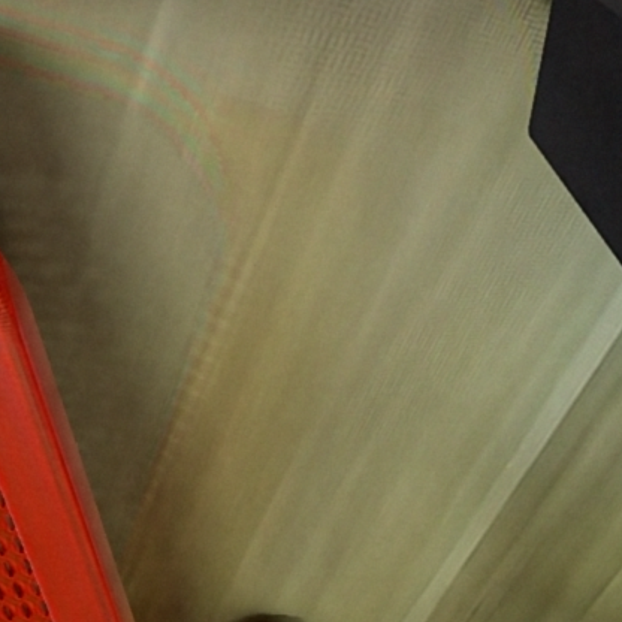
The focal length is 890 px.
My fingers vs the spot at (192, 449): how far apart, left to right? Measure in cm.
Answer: 1.7 centimeters to the left
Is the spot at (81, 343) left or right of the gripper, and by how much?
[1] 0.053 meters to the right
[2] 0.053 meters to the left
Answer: [2] 0.053 meters to the left
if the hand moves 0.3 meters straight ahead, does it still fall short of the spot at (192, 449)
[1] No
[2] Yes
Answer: [1] No
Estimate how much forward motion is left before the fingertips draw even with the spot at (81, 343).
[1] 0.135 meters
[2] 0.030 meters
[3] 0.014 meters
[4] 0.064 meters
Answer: [1] 0.135 meters
